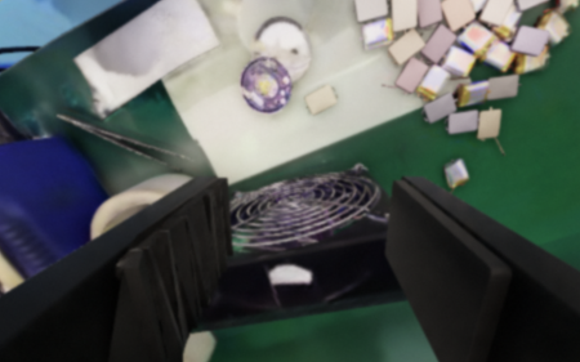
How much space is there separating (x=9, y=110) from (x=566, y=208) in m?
0.527

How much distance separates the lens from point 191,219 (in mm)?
59

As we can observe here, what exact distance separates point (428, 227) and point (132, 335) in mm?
59

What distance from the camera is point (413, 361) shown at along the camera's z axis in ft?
0.984

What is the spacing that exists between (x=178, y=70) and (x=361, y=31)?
154 mm

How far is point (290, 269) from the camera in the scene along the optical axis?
0.414 ft

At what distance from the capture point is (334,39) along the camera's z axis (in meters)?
0.207

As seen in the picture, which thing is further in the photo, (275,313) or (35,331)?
(275,313)

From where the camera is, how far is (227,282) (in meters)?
0.131

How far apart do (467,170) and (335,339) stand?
0.238 meters

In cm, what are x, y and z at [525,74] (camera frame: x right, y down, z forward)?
(19.2, -8.7, 20.1)

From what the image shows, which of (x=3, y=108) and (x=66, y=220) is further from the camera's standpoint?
(x=3, y=108)

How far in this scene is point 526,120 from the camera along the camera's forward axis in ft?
0.693

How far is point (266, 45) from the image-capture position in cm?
20.9

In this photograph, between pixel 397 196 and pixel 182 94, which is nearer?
pixel 397 196

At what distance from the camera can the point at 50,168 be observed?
8.80 inches

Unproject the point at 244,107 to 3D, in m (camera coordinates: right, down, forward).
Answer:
(-0.039, -0.064, 0.229)
